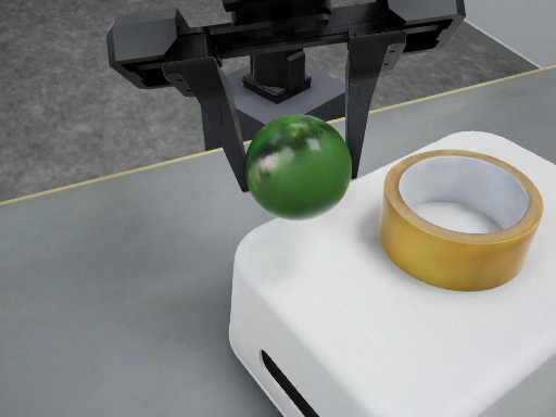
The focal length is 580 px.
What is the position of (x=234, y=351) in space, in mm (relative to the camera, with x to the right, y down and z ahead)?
(-32, 105, 423)

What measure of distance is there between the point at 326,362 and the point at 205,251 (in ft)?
0.714

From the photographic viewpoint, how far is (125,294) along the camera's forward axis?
1.539 feet

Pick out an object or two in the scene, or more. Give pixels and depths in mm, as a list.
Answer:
- green avocado (302, 161): 289 mm

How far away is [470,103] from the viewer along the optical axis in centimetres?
69.2

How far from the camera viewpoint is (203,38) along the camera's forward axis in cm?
30.7

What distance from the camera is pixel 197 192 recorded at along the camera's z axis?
1.864ft

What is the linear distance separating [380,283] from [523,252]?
0.281 ft

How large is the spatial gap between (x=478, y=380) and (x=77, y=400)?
26.4 cm

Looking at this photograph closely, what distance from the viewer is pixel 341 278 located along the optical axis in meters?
0.356

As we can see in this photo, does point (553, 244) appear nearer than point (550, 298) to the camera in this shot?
No

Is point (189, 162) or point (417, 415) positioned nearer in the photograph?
point (417, 415)

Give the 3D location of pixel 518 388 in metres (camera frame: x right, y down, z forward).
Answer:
(0.129, 0.096, 0.309)

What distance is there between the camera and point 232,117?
0.315m

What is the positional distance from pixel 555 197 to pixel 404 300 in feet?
0.514

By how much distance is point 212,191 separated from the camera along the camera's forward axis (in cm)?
56.9

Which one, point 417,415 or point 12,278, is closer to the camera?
point 417,415

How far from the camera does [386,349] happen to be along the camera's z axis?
31.5 centimetres
